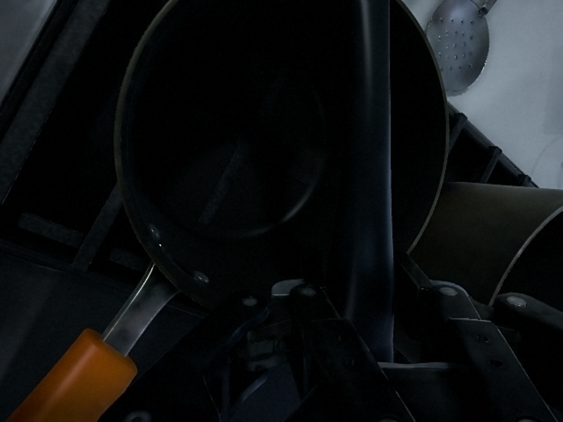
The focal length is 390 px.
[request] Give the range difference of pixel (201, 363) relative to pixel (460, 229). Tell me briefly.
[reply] Looks like -17.9 cm.
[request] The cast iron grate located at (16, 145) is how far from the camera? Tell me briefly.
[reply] Maybe 22.1 cm.
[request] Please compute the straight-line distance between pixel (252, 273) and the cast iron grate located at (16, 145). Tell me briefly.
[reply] Roughly 15.5 cm in a straight line.
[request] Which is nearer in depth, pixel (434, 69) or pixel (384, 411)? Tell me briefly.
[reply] The closer one is pixel (384, 411).
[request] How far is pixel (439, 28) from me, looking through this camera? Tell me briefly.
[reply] About 36.1 cm from the camera.
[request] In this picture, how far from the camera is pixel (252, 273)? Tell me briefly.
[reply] That's 23.6 cm.
